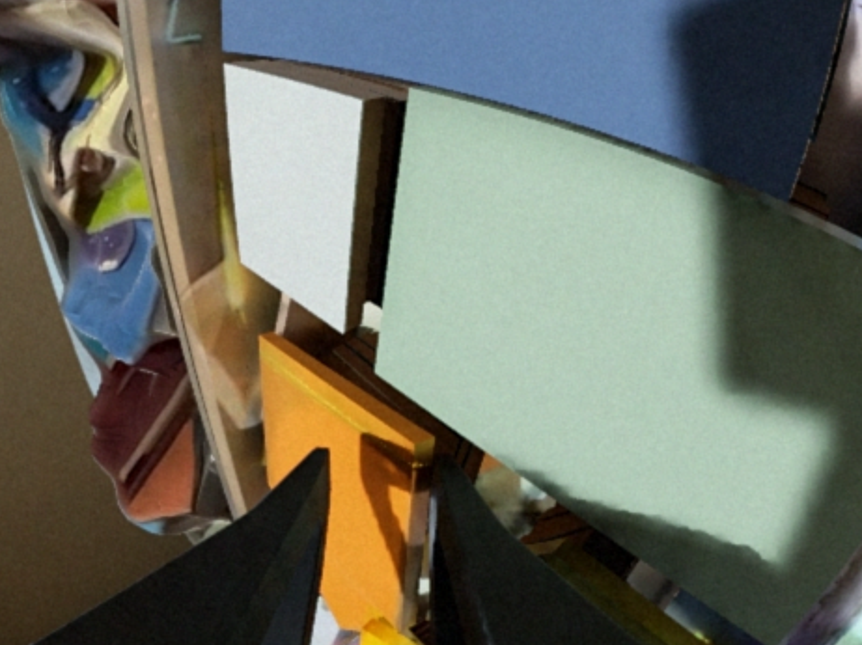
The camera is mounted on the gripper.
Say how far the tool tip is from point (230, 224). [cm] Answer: The distance separating point (230, 224) from the fingertips is 7.9 cm.
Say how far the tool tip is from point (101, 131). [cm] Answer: The distance separating point (101, 131) from the fingertips is 13.2 cm.
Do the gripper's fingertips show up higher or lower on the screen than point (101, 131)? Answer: In the image, the gripper's fingertips appear lower than point (101, 131).
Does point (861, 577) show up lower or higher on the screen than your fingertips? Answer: Point (861, 577) is lower in the photo.
